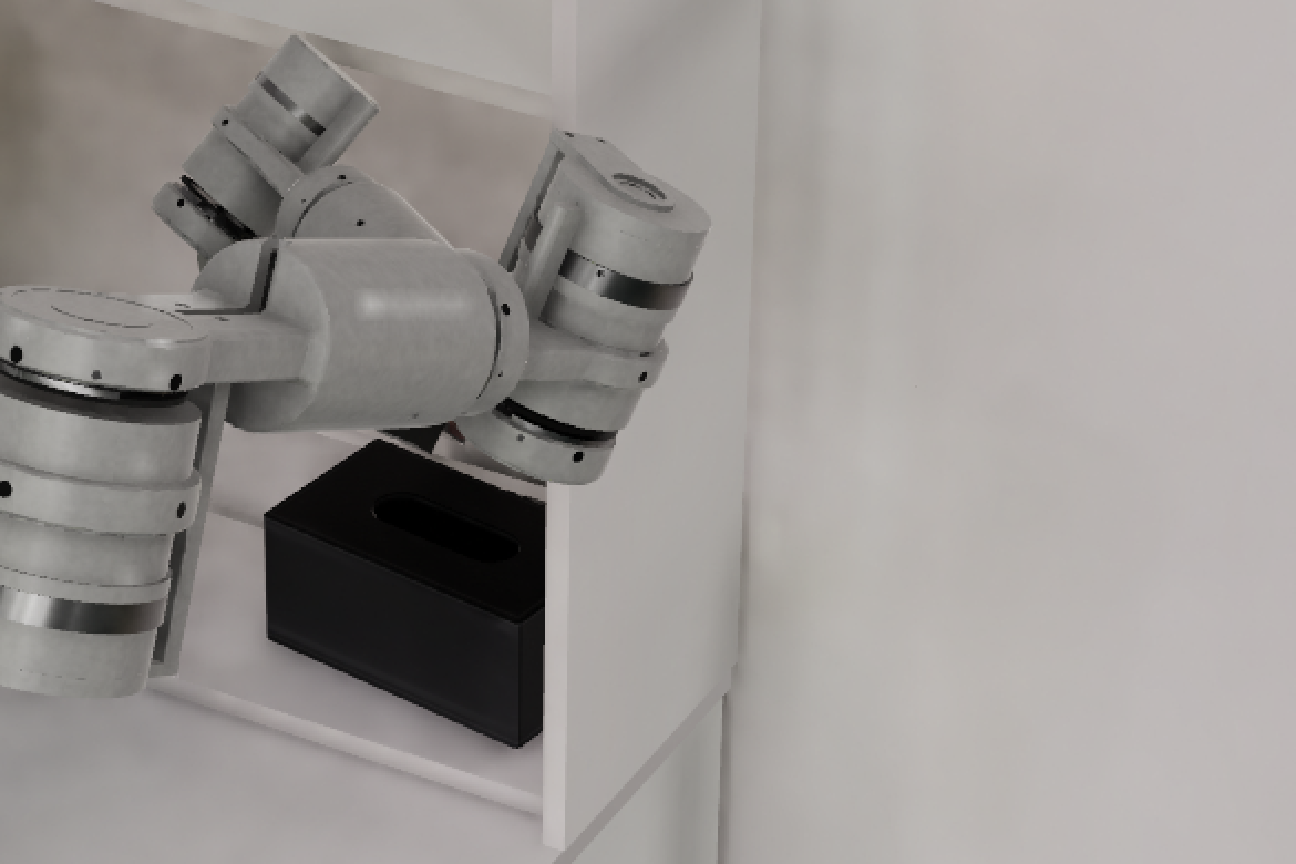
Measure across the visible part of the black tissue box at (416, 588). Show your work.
Physical size ≈ 15.2 cm
Edges: (375, 686), (466, 474)
Size in the image = √((466 - 375)² + (686 - 474)²) = 231 px
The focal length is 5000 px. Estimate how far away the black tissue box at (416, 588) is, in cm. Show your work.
Distance from the camera = focal length × physical size / size in the image = 5000 × 15.2 / 231 = 329.0 cm
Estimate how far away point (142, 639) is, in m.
2.306
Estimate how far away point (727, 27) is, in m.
2.967
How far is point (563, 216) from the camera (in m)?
2.503
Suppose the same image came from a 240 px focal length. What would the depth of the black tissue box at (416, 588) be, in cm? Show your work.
Distance from the camera = focal length × physical size / size in the image = 240 × 15.2 / 231 = 15.8 cm
